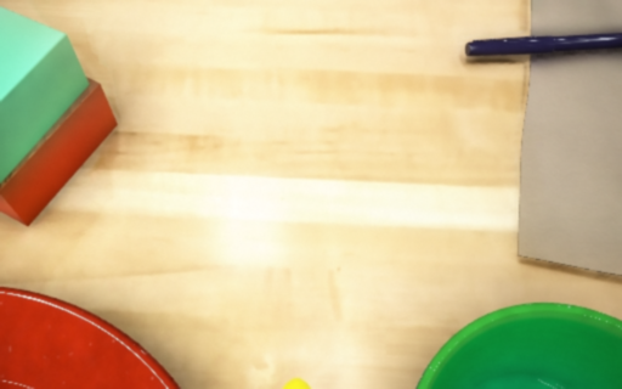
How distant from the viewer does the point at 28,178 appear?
287 millimetres

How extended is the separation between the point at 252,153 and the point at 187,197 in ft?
0.142

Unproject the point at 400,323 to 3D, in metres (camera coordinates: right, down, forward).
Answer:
(0.043, 0.062, 0.283)

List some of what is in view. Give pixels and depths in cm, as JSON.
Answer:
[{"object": "dark pen", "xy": [601, 40], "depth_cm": 36.5}, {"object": "red block", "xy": [26, 202], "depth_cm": 29.3}]

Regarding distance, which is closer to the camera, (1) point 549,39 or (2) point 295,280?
(2) point 295,280

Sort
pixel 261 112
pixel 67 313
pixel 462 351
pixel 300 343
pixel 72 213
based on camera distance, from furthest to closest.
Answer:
pixel 261 112 → pixel 72 213 → pixel 300 343 → pixel 67 313 → pixel 462 351

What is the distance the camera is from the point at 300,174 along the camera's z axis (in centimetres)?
32.4

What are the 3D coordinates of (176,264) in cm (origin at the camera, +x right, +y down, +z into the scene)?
(-6.7, 3.5, 29.6)

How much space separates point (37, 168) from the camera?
0.289 m

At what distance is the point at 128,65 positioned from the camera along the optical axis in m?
0.360

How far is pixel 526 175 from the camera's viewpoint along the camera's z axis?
32.5cm

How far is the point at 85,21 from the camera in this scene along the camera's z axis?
37.8 cm

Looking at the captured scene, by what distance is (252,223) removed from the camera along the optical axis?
30.8 centimetres

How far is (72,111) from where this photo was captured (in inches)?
11.64

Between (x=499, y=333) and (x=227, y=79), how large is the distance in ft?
0.701

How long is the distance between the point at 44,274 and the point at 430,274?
191 mm

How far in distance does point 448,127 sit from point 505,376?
14.6cm

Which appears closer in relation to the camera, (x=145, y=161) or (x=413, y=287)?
(x=413, y=287)
